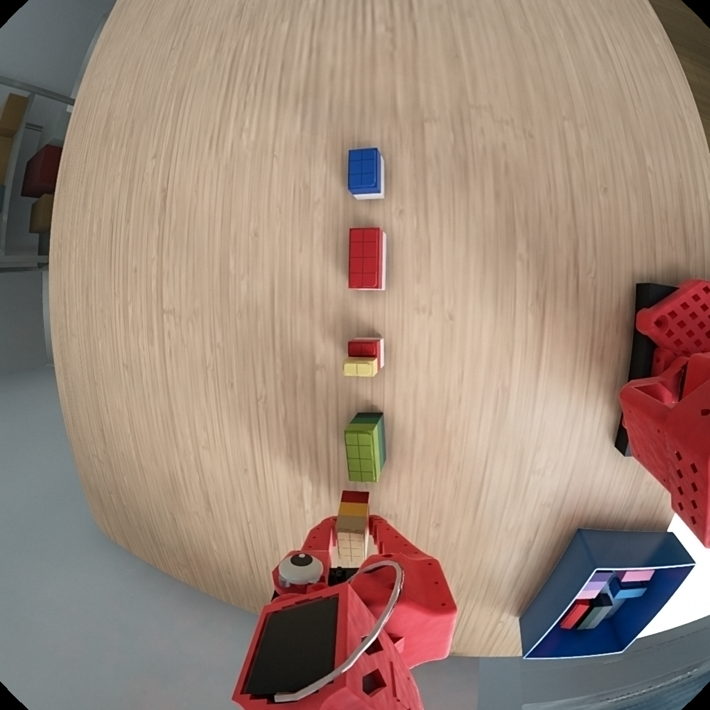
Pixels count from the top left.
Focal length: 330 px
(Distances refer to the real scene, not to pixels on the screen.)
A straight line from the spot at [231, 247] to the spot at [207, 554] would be 28.5 cm long.
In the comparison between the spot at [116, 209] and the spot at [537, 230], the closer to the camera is the spot at [537, 230].
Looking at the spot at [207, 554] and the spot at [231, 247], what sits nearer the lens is the spot at [231, 247].
